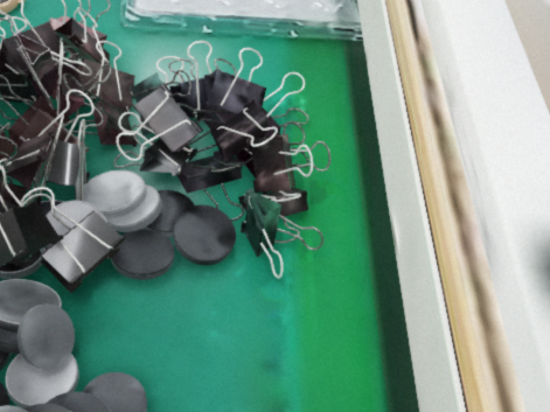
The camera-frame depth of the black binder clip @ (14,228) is 16.0 inches.
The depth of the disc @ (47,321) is 15.9 inches.
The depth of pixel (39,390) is 15.6 inches.
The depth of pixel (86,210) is 18.3 inches.
